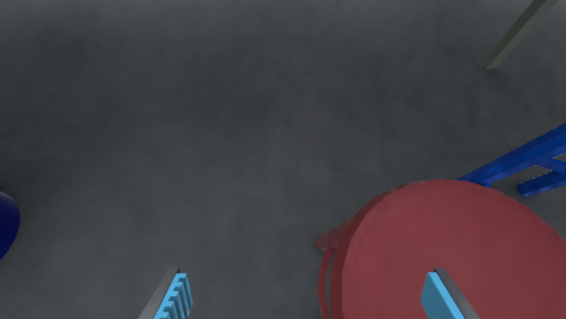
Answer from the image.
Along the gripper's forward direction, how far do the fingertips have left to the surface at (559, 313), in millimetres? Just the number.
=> 117
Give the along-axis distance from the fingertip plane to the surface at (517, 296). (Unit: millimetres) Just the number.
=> 129
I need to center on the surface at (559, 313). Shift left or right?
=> right
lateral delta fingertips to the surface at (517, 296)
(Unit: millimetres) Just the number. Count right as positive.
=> +233
